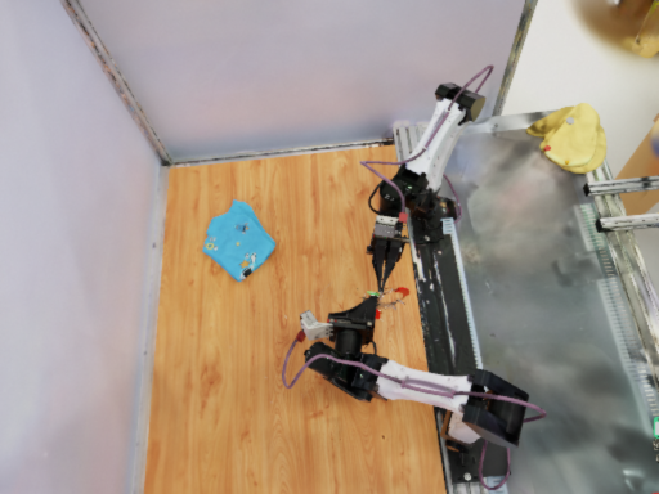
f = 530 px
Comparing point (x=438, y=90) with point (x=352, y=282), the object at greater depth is point (x=352, y=282).
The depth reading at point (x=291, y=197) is 1.6 meters.
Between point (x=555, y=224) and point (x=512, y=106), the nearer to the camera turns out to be point (x=555, y=224).
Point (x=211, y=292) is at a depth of 1.5 meters.
